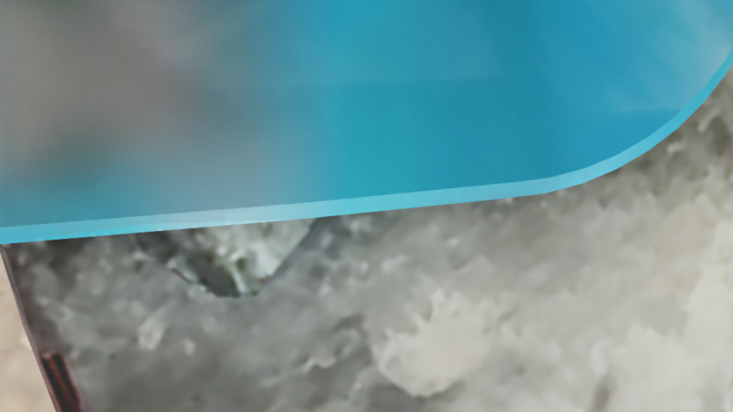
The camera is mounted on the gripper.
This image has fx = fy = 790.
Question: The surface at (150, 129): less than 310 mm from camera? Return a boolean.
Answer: true

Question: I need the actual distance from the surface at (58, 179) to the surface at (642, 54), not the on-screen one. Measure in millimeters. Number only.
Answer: 138

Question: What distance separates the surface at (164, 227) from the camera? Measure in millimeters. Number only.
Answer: 180

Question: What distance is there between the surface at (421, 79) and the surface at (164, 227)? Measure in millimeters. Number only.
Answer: 68

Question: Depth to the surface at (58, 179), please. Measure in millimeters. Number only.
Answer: 173

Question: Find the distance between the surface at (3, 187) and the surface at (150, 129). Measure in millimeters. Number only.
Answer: 34

